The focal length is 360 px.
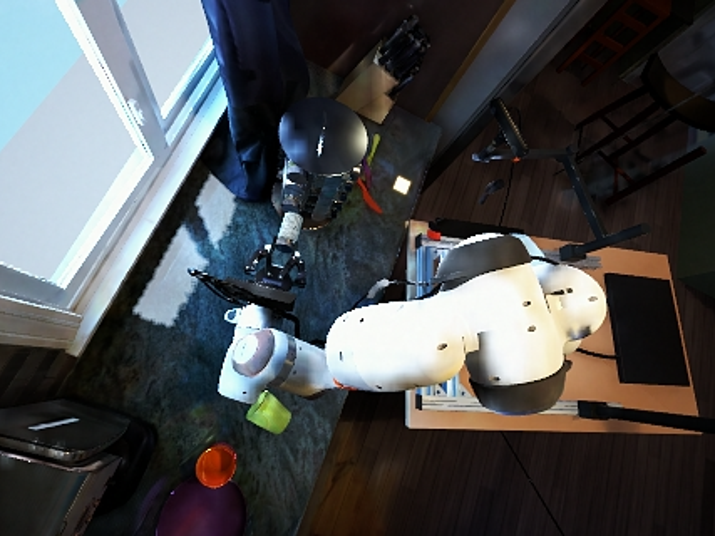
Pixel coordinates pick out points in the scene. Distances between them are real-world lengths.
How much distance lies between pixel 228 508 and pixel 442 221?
96.3 centimetres

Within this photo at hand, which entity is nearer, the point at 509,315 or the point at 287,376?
the point at 509,315

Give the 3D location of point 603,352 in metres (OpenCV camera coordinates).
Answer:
(0.793, 0.273, 1.198)

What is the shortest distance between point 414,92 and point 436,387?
0.90m

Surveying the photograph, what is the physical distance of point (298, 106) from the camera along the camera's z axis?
751 millimetres

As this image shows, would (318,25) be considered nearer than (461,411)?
No

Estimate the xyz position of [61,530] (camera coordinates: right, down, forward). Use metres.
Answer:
(-0.411, 0.363, 0.494)

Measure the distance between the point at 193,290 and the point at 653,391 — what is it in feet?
4.75

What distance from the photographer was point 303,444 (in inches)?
35.64

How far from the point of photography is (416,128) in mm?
1233

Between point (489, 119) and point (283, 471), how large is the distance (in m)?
1.20

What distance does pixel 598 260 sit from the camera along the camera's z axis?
4.071 feet

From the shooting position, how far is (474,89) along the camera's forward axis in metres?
1.12

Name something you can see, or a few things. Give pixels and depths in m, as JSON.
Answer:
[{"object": "green plastic cup", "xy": [277, 419], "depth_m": 0.845}, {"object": "steel seasoning rack", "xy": [308, 139], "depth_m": 0.735}, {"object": "wooden knife block", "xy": [377, 71], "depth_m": 1.004}, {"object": "orange plastic cup", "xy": [221, 456], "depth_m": 0.824}]

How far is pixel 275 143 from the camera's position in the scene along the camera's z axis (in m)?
1.00

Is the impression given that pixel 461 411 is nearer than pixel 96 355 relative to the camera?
No

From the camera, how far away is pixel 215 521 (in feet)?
2.68

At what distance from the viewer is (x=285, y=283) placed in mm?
781
